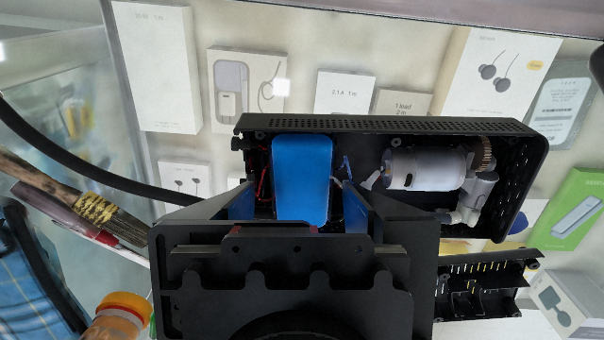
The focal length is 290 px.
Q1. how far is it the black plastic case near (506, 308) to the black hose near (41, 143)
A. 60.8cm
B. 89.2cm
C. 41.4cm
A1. C.

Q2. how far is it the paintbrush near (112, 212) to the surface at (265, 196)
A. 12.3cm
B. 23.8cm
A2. A.

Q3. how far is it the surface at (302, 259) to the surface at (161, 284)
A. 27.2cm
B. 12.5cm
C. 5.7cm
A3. C.

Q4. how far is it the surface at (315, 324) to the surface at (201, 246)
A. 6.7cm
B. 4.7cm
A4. B.

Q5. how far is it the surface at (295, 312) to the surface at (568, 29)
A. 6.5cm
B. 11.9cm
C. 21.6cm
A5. C.

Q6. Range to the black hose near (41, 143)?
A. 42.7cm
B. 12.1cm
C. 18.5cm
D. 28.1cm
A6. C.

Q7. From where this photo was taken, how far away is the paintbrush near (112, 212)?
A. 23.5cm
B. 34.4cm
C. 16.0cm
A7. A.

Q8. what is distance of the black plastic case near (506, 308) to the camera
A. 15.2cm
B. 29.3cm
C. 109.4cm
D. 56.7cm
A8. B.

